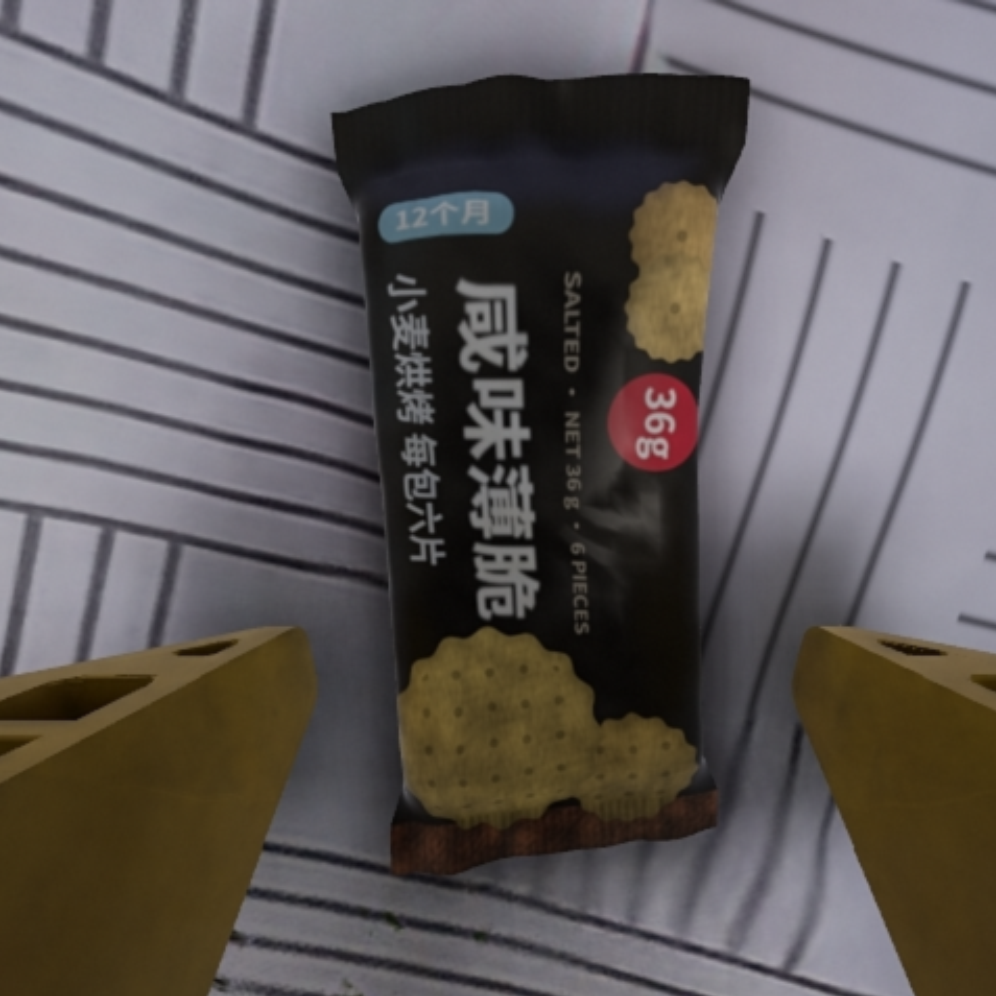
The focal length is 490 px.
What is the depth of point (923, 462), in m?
0.093
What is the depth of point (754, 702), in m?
0.097
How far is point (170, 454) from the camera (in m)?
0.090
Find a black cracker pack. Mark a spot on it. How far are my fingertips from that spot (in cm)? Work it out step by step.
Where the fingertips would meet: pixel (555, 659), depth ~ 7.7 cm
Black cracker pack: pixel (525, 683), depth ~ 8.0 cm
Forward = object depth - fingertip depth = 8.0 - 7.7 = 0.3 cm
Right of the fingertips ~ -0.5 cm
Down from the fingertips ~ 0.5 cm
Distance = sqrt(forward**2 + right**2 + down**2) = sqrt(0.3**2 + (-0.5)**2 + 0.5**2) = 0.8 cm
